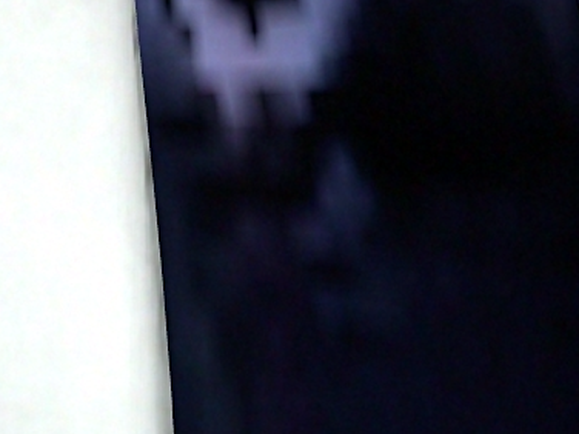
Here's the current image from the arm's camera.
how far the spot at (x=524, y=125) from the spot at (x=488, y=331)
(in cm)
about 1.7 cm
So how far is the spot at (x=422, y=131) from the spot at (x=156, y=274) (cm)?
about 2.5 cm
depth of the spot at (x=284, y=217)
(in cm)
about 14.3 cm
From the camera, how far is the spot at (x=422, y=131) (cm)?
about 14.2 cm
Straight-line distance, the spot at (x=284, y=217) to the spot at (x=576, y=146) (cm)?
about 2.3 cm
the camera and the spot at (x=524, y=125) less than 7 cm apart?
no
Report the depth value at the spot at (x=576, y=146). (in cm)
about 14.3 cm
